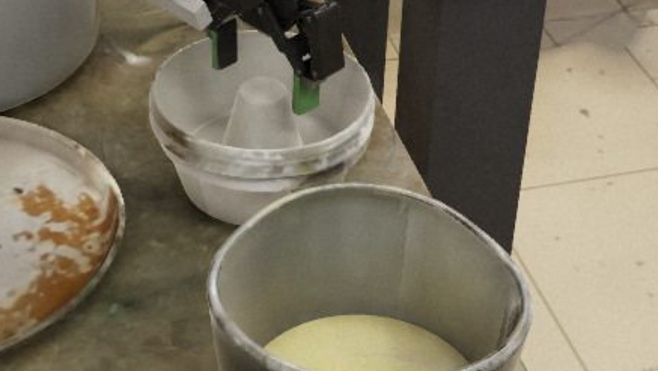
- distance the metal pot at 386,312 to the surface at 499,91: 709 millimeters.
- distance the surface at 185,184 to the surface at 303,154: 128 millimeters.
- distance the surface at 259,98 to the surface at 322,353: 238 millimeters.
